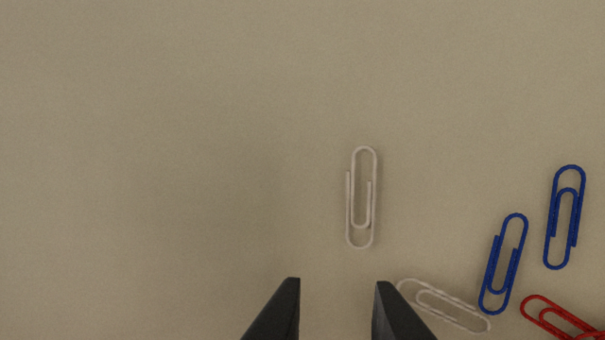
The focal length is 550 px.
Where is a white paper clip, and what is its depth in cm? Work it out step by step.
Location: (349, 191)
Edge pixels: (359, 250), (362, 144)
Size in the image = √((362 − 359)² + (250 − 144)²) = 106 px
Physical size ≈ 2.7 cm
Distance = focal length × physical size / size in the image = 550 × 2.7 / 106 = 14.0 cm
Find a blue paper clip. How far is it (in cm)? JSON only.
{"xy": [575, 209], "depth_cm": 13.1}
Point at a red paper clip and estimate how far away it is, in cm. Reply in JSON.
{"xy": [559, 310], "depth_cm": 13.9}
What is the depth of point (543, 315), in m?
0.140
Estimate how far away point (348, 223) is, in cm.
13.6
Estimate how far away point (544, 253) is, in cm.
13.5
